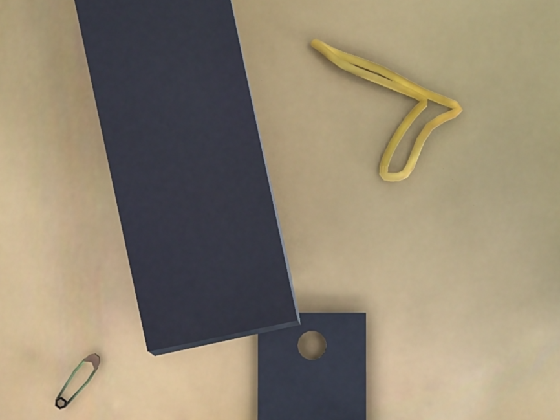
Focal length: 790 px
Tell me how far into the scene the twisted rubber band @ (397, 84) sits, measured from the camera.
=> 22.9 cm
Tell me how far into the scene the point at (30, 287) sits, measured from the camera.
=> 23.4 cm
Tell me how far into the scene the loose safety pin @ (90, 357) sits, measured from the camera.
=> 23.3 cm
